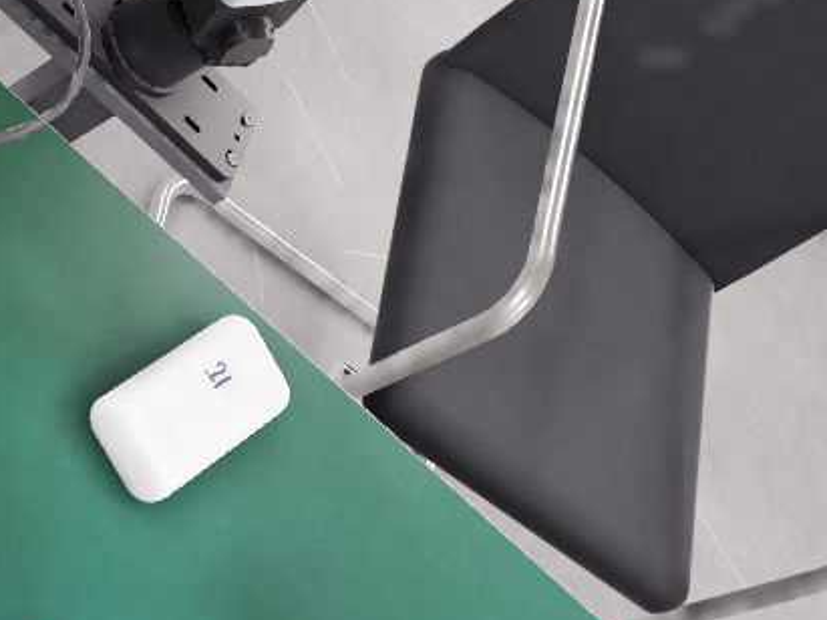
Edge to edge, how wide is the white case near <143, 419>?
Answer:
I'd put it at 0.070 meters.
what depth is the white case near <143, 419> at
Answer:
That's 1.176 meters.
